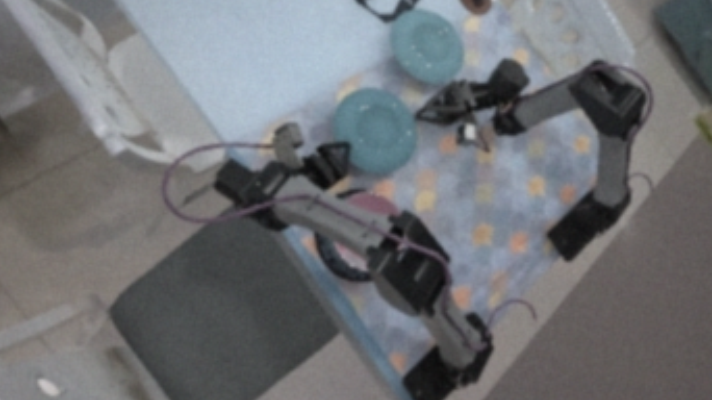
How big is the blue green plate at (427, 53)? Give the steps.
Actual size ≈ 17.7 cm
Edge pixels: (397, 16), (455, 74)
Size in the image = sqrt((455 - 397)^2 + (74 - 16)^2) = 82 px
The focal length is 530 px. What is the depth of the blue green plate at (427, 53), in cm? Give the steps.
Depth = focal length * actual size / size in the image = 530 * 17.7 / 82 = 114.4 cm
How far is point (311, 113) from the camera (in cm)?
107.2
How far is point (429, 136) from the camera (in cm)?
117.6
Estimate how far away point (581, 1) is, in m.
1.329
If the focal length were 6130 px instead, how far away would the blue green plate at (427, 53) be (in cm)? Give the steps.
Depth = focal length * actual size / size in the image = 6130 * 17.7 / 82 = 1323.2 cm
